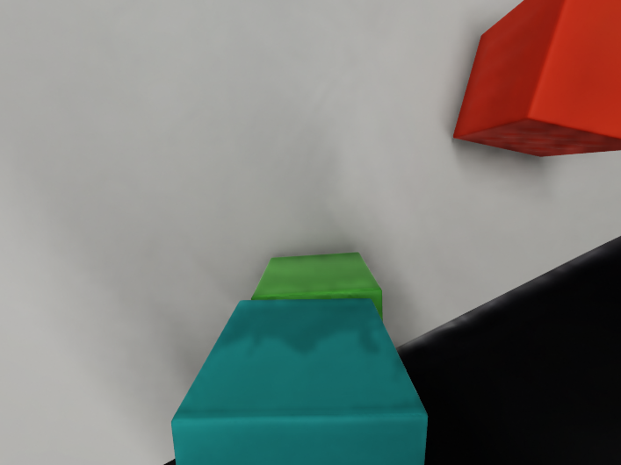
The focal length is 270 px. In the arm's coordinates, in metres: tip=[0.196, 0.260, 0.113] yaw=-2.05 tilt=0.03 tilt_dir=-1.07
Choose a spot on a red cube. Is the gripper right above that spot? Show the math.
Red cube: at (530, 84)
Where the gripper would land: (309, 352)
Offset right in the picture ≈ 0.083 m
Offset up in the picture ≈ 0.107 m
Picture right, in the arm's axes = (cos(yaw), sin(yaw)) = (cos(-2.05), sin(-2.05)) = (-0.461, -0.887)
Picture up, in the arm's axes = (-sin(yaw), cos(yaw)) = (0.887, -0.461)
Move = offset right * picture right + offset up * picture up = 0.083 * (-0.461, -0.887) + 0.107 * (0.887, -0.461) = (0.057, -0.123) m
New position = tip + move = (0.196, 0.260) + (0.057, -0.123) = (0.253, 0.137) m
Length of the move = sqrt(0.057^2 + (-0.123)^2) = 0.136 m
Lined up (within 0.02 m)? 0.136 >= 0.02, so no
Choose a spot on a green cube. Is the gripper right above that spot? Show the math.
Green cube: at (292, 278)
Where the gripper would land: (309, 352)
Offset right in the picture ≈ -0.008 m
Offset up in the picture ≈ 0.025 m
Picture right, in the arm's axes = (cos(yaw), sin(yaw)) = (cos(-2.05), sin(-2.05)) = (-0.461, -0.887)
Picture up, in the arm's axes = (-sin(yaw), cos(yaw)) = (0.887, -0.461)
Move = offset right * picture right + offset up * picture up = -0.008 * (-0.461, -0.887) + 0.025 * (0.887, -0.461) = (0.026, -0.004) m
New position = tip + move = (0.196, 0.260) + (0.026, -0.004) = (0.222, 0.256) m
Length of the move = sqrt(0.026^2 + (-0.004)^2) = 0.026 m
Lined up (within 0.02 m)? 0.026 >= 0.02, so no
